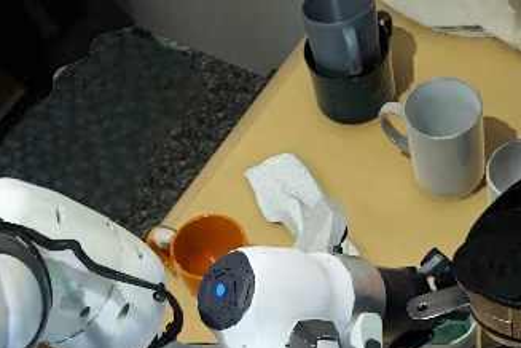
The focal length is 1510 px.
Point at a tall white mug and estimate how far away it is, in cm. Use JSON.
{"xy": [454, 130], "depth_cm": 176.4}
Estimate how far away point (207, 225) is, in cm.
169.2
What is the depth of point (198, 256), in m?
1.720
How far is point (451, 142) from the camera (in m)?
1.655
